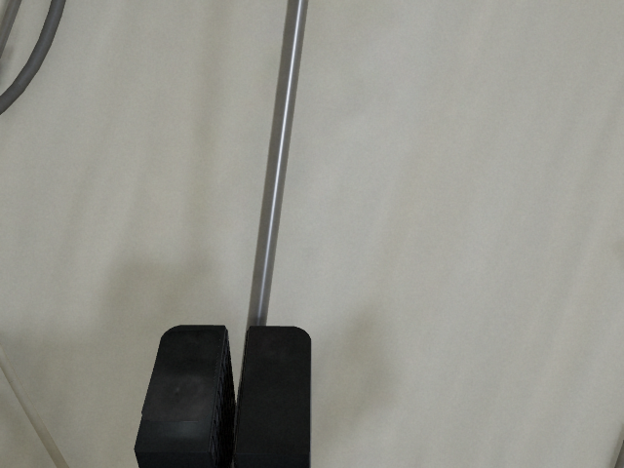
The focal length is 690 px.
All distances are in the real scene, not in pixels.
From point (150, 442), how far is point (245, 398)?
11mm

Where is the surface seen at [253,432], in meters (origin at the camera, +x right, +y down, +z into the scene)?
(-0.006, 0.021, 0.073)

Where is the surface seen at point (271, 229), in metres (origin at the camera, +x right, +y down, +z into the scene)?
(-0.005, -0.001, 0.087)

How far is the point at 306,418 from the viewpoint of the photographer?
74 millimetres

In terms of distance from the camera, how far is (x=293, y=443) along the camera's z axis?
0.235 ft

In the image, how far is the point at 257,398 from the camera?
0.076 meters

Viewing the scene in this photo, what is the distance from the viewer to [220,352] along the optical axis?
0.082 metres

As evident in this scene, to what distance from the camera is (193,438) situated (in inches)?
2.85

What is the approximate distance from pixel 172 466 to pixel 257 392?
12 millimetres

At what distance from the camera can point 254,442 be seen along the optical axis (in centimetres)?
7.2

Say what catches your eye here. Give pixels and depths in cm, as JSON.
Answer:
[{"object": "thin silver metal rod", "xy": [285, 121], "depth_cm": 8.5}, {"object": "pale wire", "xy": [49, 441], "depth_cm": 12.9}]

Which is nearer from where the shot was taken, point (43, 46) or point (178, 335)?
point (178, 335)

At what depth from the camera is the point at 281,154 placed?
0.281ft

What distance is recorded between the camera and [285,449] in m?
0.071

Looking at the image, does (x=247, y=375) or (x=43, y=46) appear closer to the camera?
(x=247, y=375)
